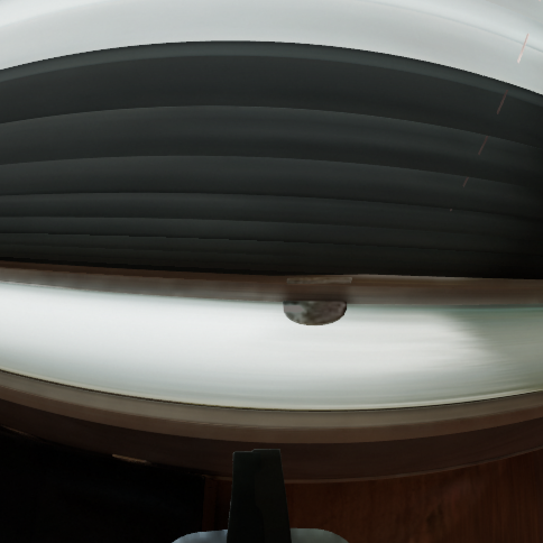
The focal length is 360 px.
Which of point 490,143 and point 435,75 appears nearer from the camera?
point 435,75

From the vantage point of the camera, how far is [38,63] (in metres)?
0.09

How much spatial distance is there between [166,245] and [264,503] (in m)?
0.12

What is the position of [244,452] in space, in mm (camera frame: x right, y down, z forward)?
(-6, 45, 81)

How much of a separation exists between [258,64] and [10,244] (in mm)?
154

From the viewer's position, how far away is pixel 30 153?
114 mm

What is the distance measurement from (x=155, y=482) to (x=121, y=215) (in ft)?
2.48

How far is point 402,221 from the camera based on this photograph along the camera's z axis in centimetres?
14.4

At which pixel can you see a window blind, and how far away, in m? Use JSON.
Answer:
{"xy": [40, 168], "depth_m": 0.129}

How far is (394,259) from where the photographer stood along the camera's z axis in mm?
161

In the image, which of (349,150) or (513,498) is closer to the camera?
(349,150)

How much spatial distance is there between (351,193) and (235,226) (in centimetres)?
5.2

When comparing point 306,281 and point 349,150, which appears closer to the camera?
point 349,150

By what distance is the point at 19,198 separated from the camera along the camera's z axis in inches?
5.50

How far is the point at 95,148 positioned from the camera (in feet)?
0.38

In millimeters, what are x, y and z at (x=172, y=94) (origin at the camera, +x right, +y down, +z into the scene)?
(-31, -56, 101)

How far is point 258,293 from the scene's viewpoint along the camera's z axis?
177mm

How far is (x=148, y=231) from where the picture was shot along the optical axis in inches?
5.92
